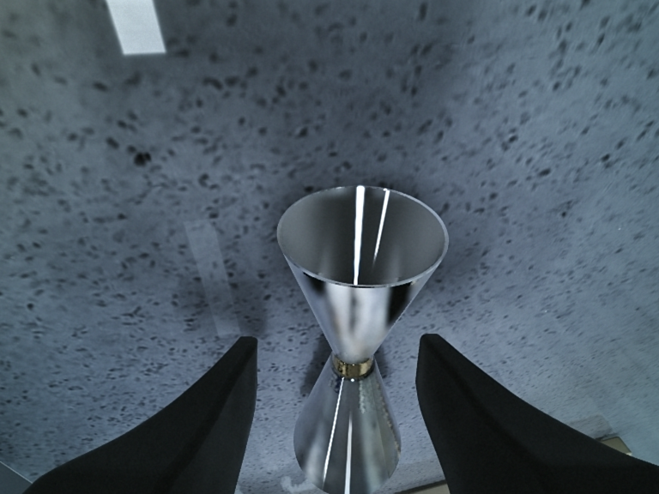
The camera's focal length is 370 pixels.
How far into the scene is the spot at pixel (148, 273), counting from the camera? Tell me briefly.

111 millimetres from the camera.

Give me the direct distance from the spot at pixel (462, 367) to the silver metal jigger at (347, 413). Tell me briefly.

Estimated: 49 millimetres.

Depth of the silver metal jigger at (347, 413) from the viewer? Answer in a sentence.

I'd estimate 125 millimetres.

Depth comparison between the spot at pixel (303, 358) and the spot at pixel (462, 367): which is farther? Answer in a sentence.

I'd go with the spot at pixel (303, 358).

what is distance of the spot at pixel (372, 457) to the camera
Tell me briefly.

137 millimetres.

